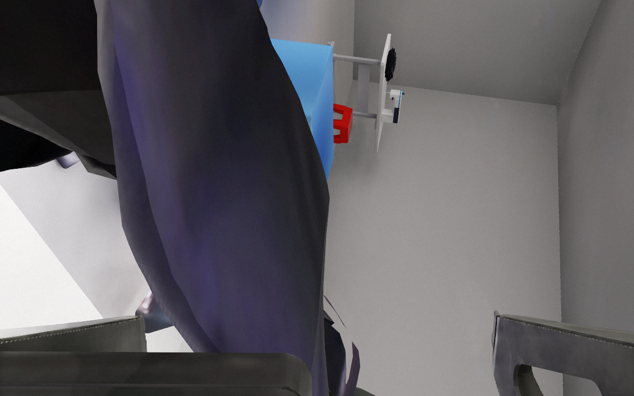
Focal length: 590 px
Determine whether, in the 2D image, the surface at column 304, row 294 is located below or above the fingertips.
In the 2D image, the surface at column 304, row 294 is above the fingertips.

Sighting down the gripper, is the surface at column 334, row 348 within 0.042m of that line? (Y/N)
N

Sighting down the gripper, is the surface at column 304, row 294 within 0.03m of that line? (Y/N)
Y

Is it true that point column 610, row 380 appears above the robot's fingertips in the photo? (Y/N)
N.

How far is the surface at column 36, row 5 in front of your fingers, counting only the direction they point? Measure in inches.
Approximately 4in.

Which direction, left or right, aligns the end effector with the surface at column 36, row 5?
Should be left.

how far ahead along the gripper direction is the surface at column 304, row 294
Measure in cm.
Approx. 7cm.

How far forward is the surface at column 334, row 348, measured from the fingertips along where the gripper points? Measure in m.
Still 0.19m.

